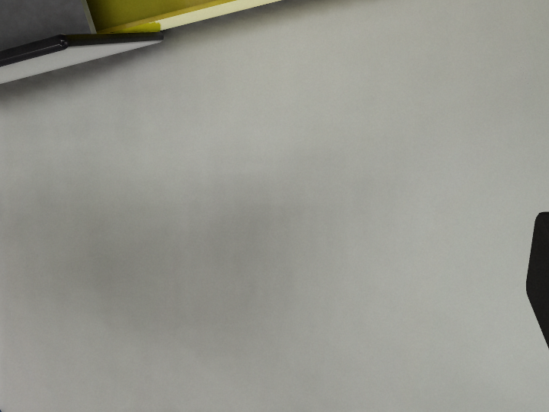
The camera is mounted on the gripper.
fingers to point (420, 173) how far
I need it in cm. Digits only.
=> 15.6
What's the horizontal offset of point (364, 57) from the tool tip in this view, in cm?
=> right: 3.4
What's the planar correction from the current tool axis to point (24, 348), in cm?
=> left: 13.1; down: 12.9
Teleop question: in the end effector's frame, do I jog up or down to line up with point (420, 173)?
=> down
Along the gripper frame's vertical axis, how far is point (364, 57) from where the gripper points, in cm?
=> up: 1.7
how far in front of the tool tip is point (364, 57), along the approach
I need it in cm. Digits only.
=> 14.6
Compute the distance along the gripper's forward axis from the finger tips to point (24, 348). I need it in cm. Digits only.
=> 16.3
